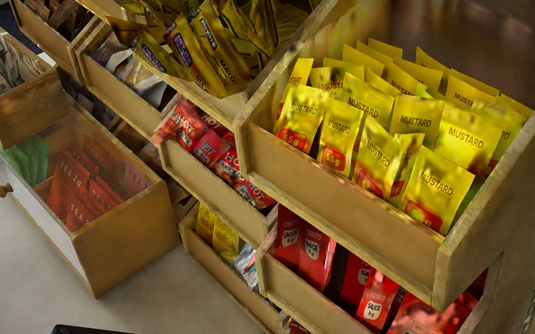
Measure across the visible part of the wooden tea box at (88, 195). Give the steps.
Real size ≈ 19.4 cm
Opposite edges: (32, 135), (151, 263)
Apparent size = √((151 − 32)² + (263 − 135)²) = 175 px
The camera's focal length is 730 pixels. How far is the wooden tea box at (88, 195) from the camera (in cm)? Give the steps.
Depth = focal length × real size / apparent size = 730 × 19.4 / 175 = 80.9 cm
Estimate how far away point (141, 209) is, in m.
0.730
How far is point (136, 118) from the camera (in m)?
0.739
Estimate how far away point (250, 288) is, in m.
0.682
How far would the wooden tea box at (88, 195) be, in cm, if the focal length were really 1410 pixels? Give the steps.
Depth = focal length × real size / apparent size = 1410 × 19.4 / 175 = 156.3 cm
